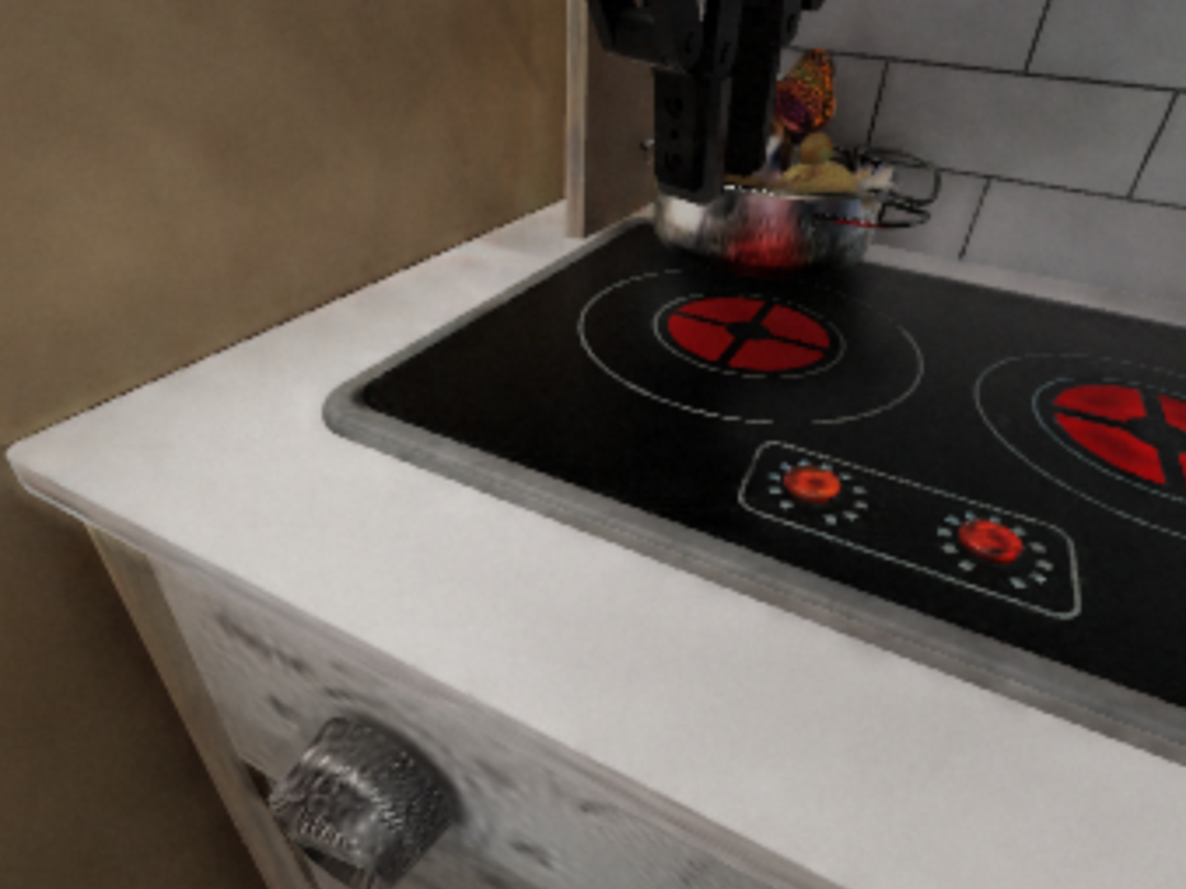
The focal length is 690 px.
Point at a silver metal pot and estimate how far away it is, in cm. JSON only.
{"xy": [802, 218], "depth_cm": 23.5}
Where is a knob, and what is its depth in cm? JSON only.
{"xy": [348, 768], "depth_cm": 15.0}
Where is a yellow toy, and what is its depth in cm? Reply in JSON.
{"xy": [809, 169], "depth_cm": 24.0}
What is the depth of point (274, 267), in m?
0.21
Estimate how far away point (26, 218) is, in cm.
14.8
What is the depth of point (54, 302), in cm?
15.8
